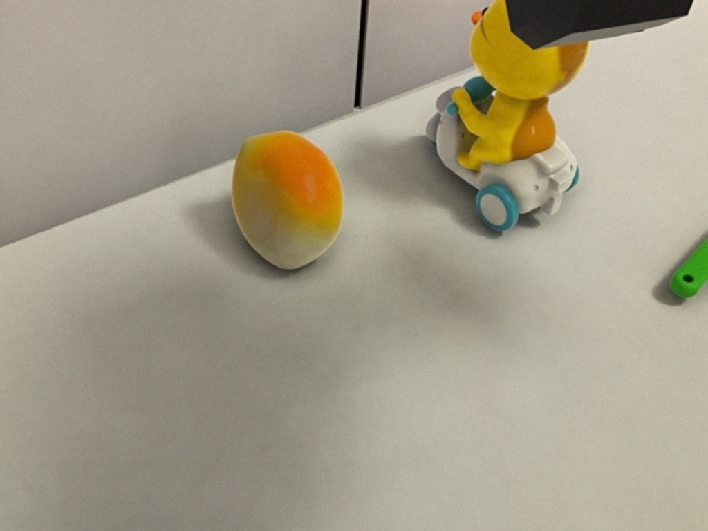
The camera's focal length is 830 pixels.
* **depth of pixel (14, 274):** 15 inches
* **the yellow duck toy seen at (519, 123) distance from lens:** 16 inches
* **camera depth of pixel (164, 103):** 16 inches
